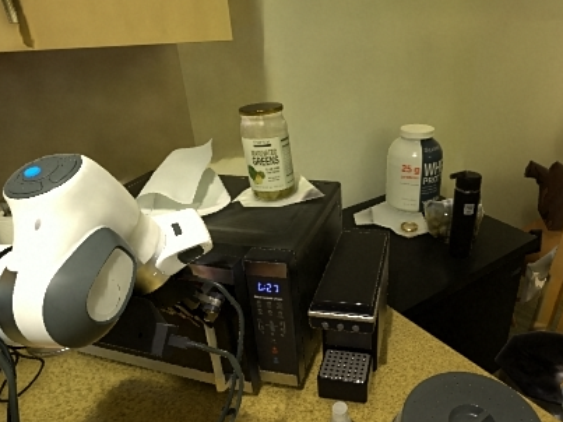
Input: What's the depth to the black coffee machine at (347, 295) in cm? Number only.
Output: 69.8
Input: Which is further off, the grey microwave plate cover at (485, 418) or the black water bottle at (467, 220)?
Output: black water bottle
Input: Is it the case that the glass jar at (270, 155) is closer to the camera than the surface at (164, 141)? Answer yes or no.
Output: yes
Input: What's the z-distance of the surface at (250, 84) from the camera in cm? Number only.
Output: 127.3
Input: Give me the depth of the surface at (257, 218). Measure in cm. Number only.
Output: 81.0
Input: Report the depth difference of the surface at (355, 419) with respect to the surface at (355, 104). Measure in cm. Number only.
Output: -77.5
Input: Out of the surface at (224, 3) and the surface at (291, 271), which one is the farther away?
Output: surface at (224, 3)
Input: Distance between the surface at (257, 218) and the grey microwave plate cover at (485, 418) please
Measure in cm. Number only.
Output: 51.4
